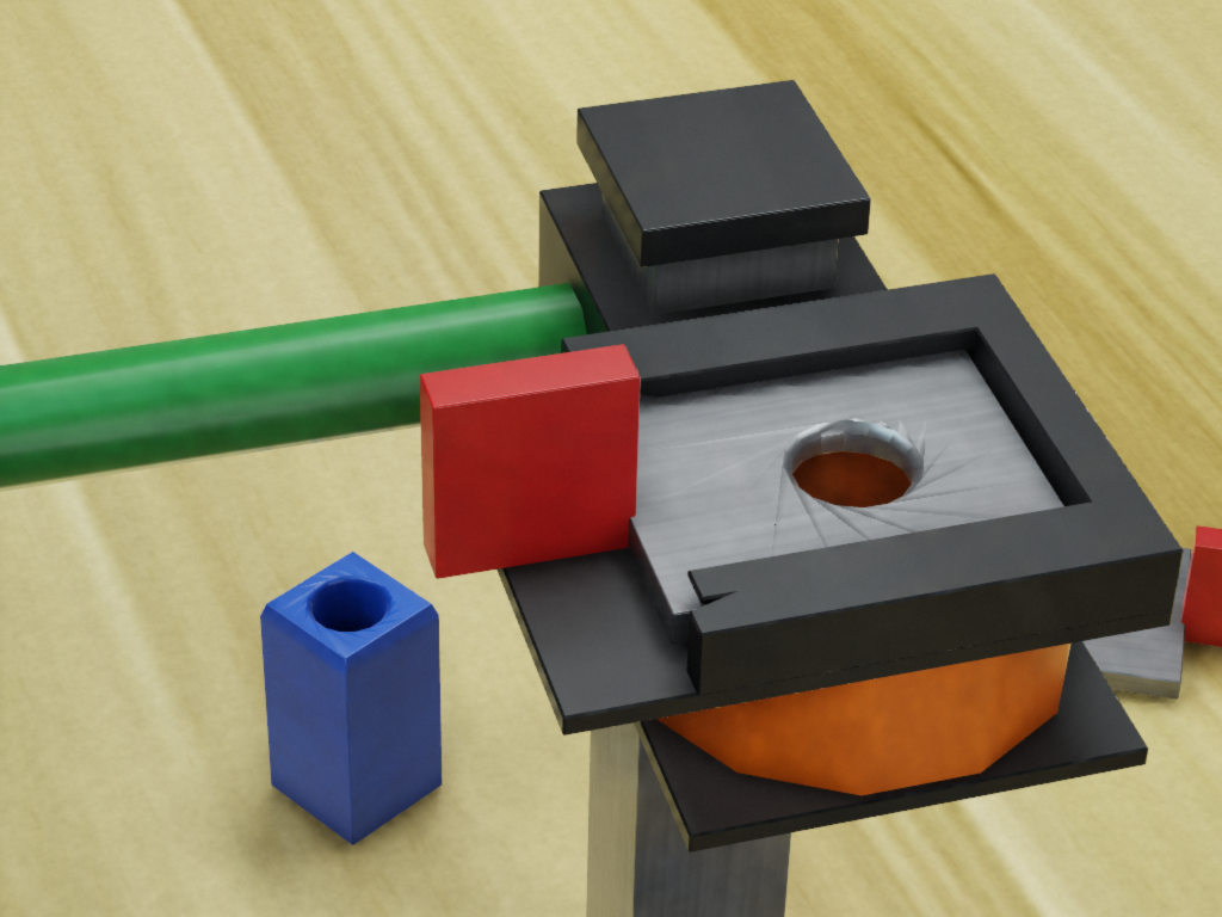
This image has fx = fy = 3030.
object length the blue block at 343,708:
5.5 cm
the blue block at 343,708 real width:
3.3 cm
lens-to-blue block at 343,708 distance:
56.2 cm
